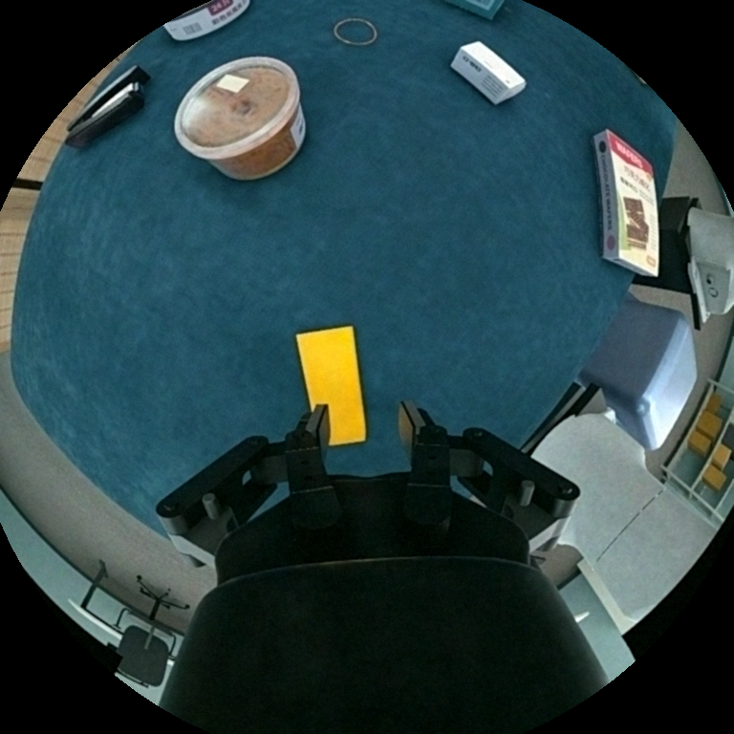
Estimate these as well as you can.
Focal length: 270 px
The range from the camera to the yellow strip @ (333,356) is 0.216 m.
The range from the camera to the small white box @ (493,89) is 0.134 m.
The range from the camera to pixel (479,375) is 0.234 m.
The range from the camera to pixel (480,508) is 0.066 m.
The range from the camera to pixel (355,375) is 0.222 m.
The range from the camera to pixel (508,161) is 0.173 m.
